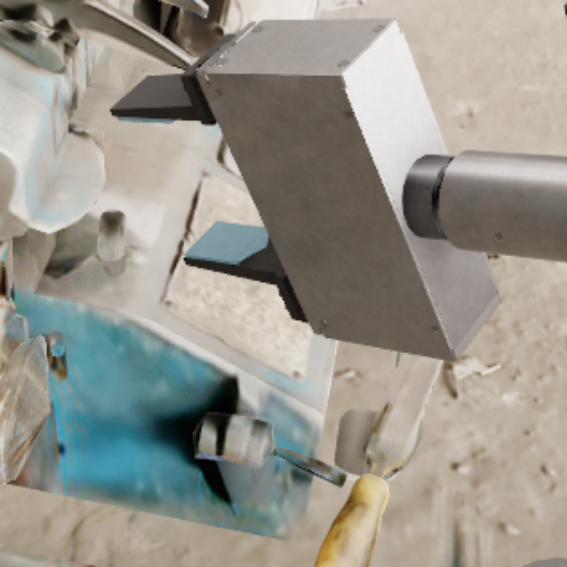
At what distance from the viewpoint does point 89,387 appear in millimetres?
879

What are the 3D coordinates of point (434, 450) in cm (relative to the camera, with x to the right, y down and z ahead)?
(20.1, 22.1, 198.4)

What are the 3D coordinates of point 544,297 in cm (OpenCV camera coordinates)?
(39.7, 2.0, 224.7)

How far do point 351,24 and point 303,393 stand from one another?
312 millimetres

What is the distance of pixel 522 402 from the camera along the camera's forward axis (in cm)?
207.3

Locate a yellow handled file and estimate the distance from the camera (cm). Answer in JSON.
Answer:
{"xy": [359, 522], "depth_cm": 85.2}

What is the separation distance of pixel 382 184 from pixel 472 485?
1.394 metres

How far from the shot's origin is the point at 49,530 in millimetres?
1816

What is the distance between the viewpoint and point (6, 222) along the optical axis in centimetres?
78.8

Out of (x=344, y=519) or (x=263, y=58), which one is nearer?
(x=263, y=58)

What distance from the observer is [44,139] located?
2.626 feet

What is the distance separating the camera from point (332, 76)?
1.887ft

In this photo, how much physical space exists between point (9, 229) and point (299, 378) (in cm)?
19.8

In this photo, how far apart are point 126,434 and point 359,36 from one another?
15.09 inches

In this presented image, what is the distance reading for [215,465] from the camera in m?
0.905

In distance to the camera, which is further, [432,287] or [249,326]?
[249,326]

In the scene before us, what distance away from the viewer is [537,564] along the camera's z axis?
1.325 meters
